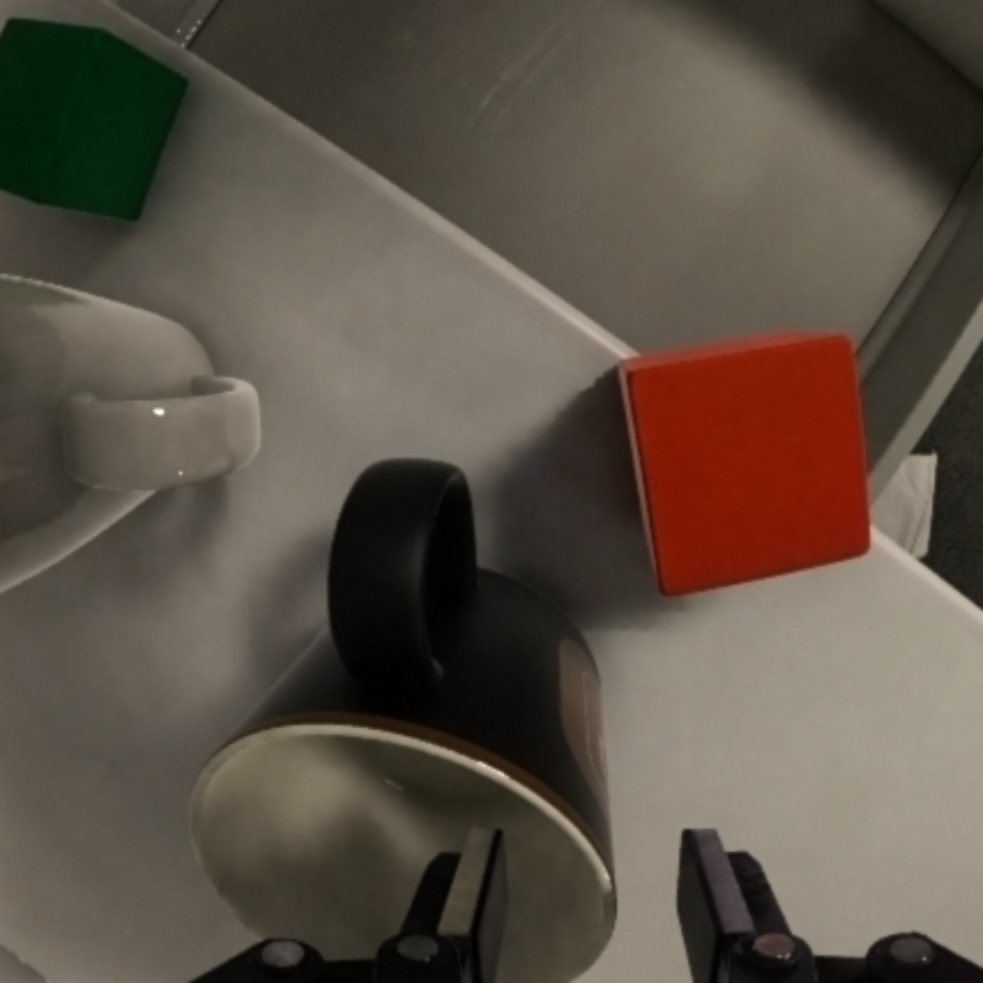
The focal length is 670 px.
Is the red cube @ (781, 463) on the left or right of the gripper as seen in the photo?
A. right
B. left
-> A
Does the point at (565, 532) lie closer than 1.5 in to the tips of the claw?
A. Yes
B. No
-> B
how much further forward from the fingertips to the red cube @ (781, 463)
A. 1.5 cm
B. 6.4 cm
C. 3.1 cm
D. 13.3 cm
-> A
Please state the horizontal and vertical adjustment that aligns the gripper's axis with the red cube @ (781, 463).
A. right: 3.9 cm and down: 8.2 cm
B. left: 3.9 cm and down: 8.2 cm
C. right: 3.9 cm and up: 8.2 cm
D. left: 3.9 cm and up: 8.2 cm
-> C
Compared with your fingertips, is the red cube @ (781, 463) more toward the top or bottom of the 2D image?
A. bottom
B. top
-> B
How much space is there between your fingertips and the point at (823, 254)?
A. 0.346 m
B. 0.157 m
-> A
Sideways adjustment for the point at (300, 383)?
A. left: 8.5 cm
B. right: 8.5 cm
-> A
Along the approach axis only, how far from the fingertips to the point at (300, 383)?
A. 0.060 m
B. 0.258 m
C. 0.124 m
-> A
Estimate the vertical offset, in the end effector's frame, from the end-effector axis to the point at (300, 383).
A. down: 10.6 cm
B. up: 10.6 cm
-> B
